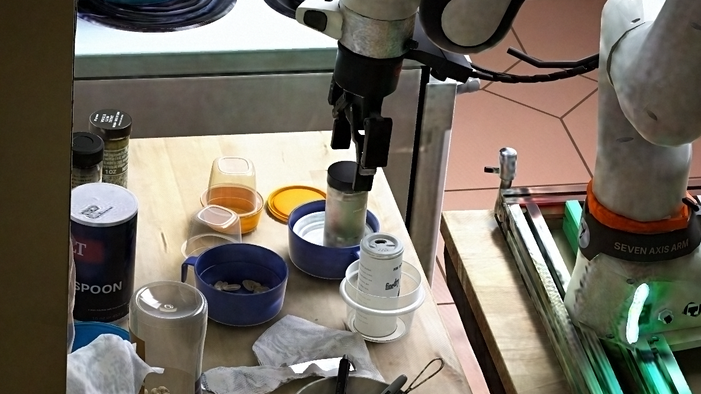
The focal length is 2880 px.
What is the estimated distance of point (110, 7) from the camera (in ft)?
12.556

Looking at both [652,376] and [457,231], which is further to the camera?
[457,231]

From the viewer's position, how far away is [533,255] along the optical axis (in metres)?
3.414

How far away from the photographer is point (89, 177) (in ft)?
10.877

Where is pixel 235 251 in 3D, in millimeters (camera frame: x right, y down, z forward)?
(-131, 62, 3293)

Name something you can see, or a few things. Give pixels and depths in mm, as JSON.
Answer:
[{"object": "white napkin", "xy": [227, 383], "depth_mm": 3098}, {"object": "clear plastic tub", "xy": [392, 315], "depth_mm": 3191}, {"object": "blue plastic cup", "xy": [250, 308], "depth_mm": 3215}]

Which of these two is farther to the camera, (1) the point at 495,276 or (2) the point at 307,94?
(2) the point at 307,94

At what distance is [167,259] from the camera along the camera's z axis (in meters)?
3.343

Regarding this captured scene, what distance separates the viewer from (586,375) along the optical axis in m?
3.211

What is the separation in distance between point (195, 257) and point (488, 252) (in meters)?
0.408

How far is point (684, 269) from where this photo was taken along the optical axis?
128.32 inches

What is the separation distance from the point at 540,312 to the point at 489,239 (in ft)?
0.572

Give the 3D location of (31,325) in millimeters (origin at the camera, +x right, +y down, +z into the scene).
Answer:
(-247, 100, 2224)

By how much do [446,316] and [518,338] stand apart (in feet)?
5.098

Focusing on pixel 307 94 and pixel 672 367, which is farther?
pixel 307 94

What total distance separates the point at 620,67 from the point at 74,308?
2.170 ft

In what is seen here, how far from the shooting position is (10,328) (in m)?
2.222

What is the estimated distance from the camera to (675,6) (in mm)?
3082
